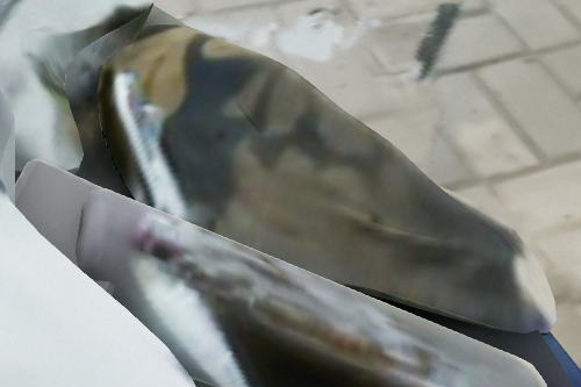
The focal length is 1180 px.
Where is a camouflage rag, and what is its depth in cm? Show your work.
Position in the image: (354, 205)
Edge pixels: (98, 86), (541, 267)
Span in the image = √((541 - 98)² + (267 - 86)²) = 479 px
True span ≈ 11.8 cm
Distance = focal length · true span / span in the image = 1180 · 11.8 / 479 = 29.1 cm
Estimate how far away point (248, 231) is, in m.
0.278
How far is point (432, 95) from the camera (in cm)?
159.1
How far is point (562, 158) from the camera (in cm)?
153.2
